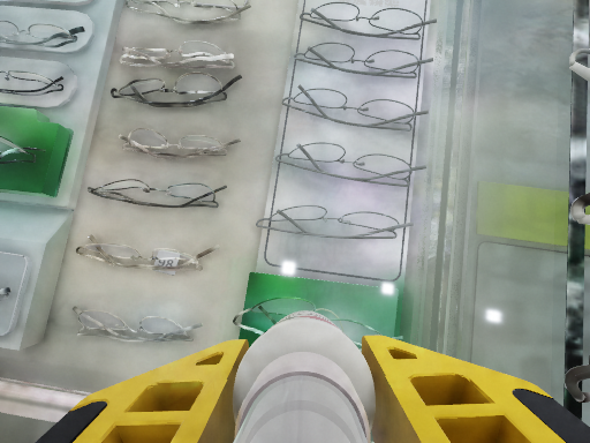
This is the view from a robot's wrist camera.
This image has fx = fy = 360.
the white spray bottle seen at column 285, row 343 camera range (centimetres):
6.8
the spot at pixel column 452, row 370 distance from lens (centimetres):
7.0
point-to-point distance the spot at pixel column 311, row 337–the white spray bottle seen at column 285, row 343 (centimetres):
0.5
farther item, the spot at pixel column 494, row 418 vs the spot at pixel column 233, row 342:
spot at pixel column 233, row 342
